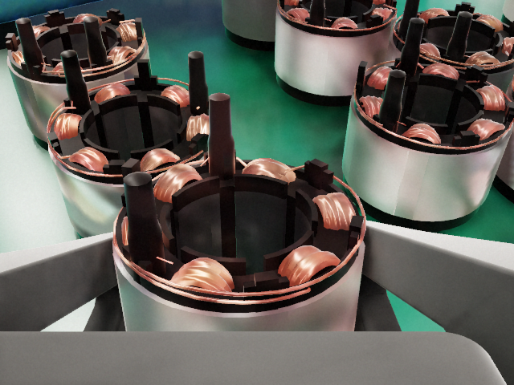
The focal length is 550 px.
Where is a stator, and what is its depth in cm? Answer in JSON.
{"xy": [231, 253], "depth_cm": 13.1}
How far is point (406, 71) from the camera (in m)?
0.184
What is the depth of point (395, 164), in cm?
16.1
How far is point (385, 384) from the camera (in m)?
0.041
